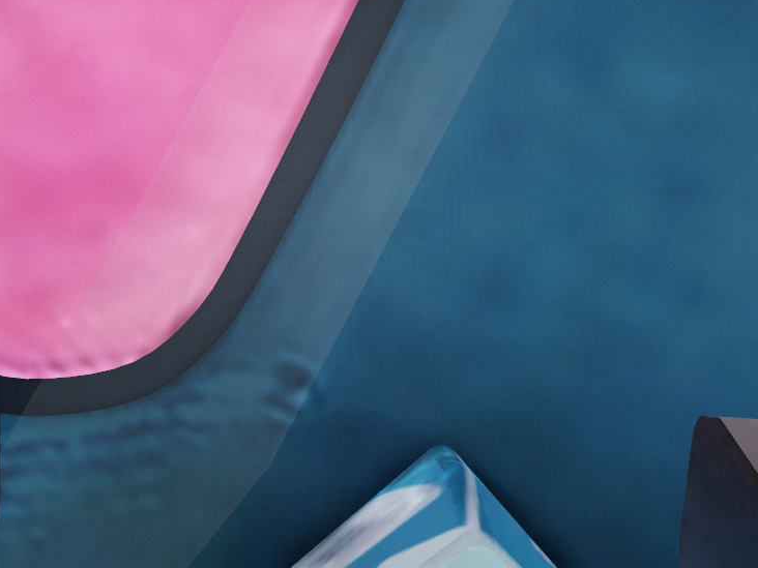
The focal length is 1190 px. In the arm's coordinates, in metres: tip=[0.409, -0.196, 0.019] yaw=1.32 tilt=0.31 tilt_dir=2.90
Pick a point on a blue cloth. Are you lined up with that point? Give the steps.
Blue cloth: at (136, 377)
Going straight down, the gripper lands at: (348, 379)
Error right in the image ~ -0.045 m
Error up in the image ~ -0.002 m
Image right, in the arm's axes = (cos(yaw), sin(yaw)) = (cos(1.32), sin(1.32)) = (0.248, 0.969)
Image up, in the arm's axes = (-sin(yaw), cos(yaw)) = (-0.969, 0.248)
Move = error right * image right + error up * image up = -0.045 * (0.248, 0.969) + (-0.002) * (-0.969, 0.248) = (-0.009, -0.044) m
Target = tip + move = (0.409, -0.196) + (-0.009, -0.044) = (0.400, -0.240) m
Distance to move = sqrt((-0.009)**2 + (-0.044)**2) = 0.045 m
Lined up (within 0.02 m)? 0.045 >= 0.02, so no
